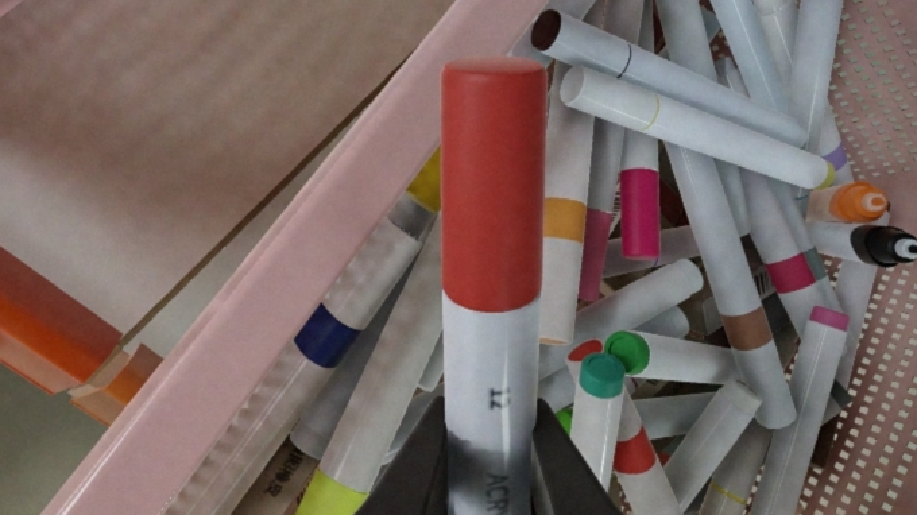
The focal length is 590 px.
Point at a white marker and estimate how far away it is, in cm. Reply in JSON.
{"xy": [484, 322], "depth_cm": 7.7}
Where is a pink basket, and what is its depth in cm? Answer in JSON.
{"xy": [131, 483], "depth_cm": 10.5}
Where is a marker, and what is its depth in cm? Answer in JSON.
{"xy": [718, 256], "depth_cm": 21.7}
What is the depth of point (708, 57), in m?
0.23
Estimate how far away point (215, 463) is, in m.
0.16
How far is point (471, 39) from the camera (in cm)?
13.3
